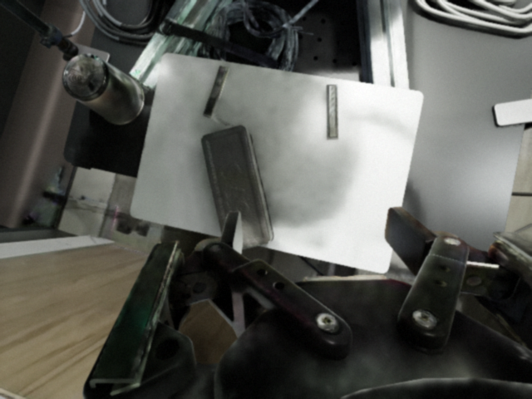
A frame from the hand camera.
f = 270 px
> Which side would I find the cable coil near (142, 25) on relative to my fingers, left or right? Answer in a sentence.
To grasp the cable coil near (142, 25), the jaws have to slide left.
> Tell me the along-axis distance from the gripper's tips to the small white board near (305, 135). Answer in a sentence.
Along where the gripper points, the separation between its tips and the small white board near (305, 135) is 15.0 cm.
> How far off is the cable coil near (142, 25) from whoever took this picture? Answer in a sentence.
The cable coil near (142, 25) appears at a camera distance of 37.3 cm.
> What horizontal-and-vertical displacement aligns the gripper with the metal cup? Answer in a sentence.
To line the gripper up with the metal cup, it should move 21.0 cm left and 7.8 cm up.
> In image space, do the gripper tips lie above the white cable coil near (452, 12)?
No.
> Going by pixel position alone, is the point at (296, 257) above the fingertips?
No.
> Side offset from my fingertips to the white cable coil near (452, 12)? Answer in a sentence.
Lining my fingers up with the white cable coil near (452, 12) takes a sideways move of 21.1 cm right.
